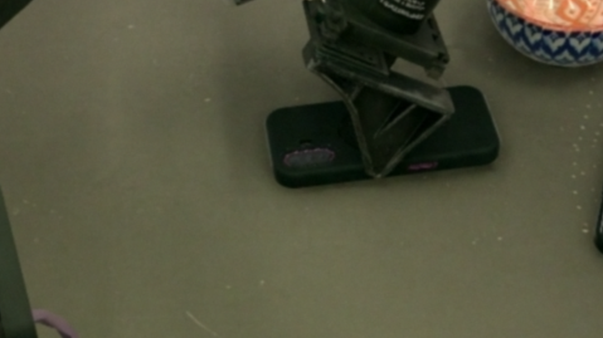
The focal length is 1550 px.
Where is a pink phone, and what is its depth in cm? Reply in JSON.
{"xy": [305, 156], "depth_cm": 102.6}
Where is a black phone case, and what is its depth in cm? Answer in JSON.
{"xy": [339, 136], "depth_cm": 103.9}
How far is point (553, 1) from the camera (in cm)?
114.5
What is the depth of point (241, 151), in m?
1.056
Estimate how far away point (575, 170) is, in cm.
102.7
